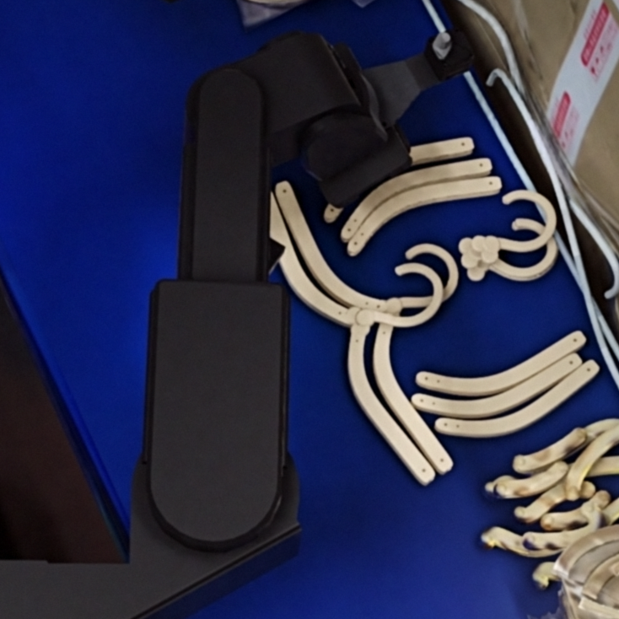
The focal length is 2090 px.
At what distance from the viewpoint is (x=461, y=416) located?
1.504 m

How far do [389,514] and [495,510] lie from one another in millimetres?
76

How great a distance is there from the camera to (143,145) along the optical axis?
1.575 metres

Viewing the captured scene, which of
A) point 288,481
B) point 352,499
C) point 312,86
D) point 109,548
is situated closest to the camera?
point 288,481

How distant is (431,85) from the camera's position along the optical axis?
1445 mm

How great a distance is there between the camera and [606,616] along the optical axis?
1392 millimetres

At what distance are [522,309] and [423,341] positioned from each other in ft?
0.255

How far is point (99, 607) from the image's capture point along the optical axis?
3.969 ft

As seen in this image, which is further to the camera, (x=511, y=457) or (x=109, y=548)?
(x=109, y=548)

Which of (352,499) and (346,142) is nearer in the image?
(346,142)

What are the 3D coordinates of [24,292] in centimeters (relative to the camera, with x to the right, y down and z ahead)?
(-20.9, -1.3, 152.9)

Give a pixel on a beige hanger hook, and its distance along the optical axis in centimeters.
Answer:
[488,250], 153.1 centimeters

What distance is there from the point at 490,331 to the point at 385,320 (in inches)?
3.13

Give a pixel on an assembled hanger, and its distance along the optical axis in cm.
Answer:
(357, 339), 151.7 cm

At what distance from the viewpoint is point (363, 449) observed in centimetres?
149.9

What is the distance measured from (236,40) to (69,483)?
0.648 metres

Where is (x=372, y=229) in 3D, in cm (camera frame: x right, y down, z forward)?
(4.6, -5.9, 154.8)

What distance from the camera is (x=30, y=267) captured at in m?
1.536

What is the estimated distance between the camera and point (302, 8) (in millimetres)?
1622
